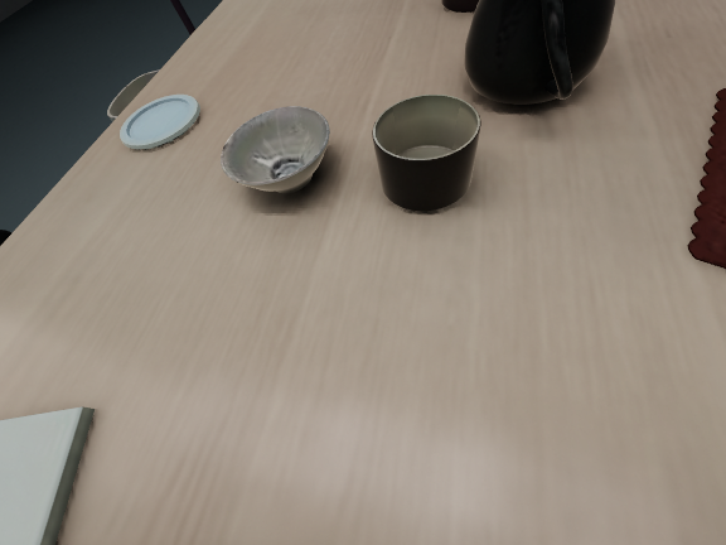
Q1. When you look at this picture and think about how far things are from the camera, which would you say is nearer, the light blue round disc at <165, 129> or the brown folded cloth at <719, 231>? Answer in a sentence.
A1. Looking at the light blue round disc at <165, 129> and the brown folded cloth at <719, 231>, what sits nearer the lens is the brown folded cloth.

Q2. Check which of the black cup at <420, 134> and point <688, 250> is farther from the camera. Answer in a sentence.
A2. Comparing the black cup at <420, 134> with point <688, 250>, the object at greater depth is the black cup at <420, 134>.

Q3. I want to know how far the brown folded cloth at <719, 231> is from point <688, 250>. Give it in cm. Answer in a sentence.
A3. The direct distance between the brown folded cloth at <719, 231> and point <688, 250> works out to 1.8cm.

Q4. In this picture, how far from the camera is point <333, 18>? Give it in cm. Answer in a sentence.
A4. The depth of point <333, 18> is 36.0cm.

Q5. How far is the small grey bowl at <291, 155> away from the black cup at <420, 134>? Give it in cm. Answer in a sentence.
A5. The distance separating the small grey bowl at <291, 155> and the black cup at <420, 134> is roughly 9.3cm.

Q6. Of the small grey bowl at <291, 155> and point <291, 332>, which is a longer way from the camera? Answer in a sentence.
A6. Comparing how far the small grey bowl at <291, 155> and point <291, 332> are from the camera, the farther is the small grey bowl at <291, 155>.

